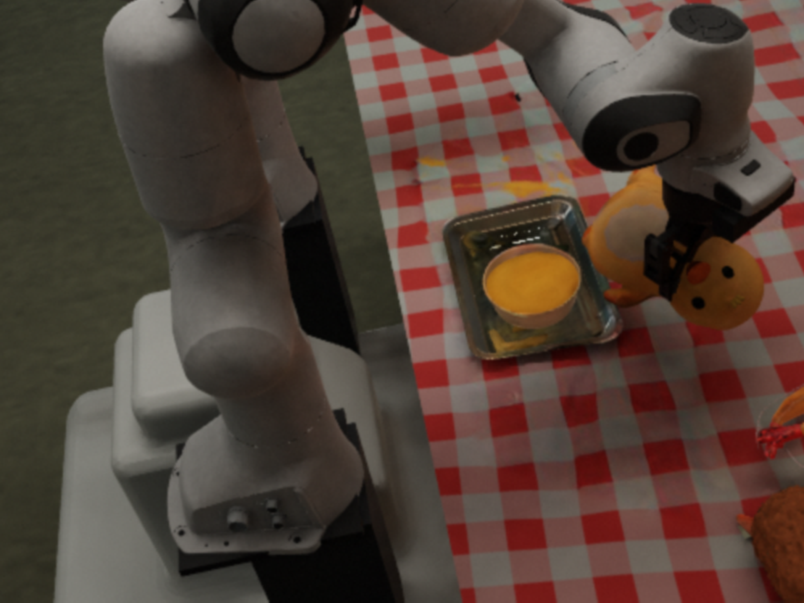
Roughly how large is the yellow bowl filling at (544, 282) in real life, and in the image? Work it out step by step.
Real span ≈ 10.9 cm
Edge pixels: (486, 282), (578, 282)
Span in pixels = 578 − 486 = 92 px
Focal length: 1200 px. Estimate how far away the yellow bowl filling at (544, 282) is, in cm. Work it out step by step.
Distance = focal length × real span ÷ span in pixels = 1200 × 10.9 ÷ 92 = 142.2 cm
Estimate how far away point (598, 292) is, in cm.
147.1
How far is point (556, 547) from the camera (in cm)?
124.6
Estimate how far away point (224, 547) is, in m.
1.303
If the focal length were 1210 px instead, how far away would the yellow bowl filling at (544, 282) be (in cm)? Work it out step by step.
Distance = focal length × real span ÷ span in pixels = 1210 × 10.9 ÷ 92 = 143.4 cm
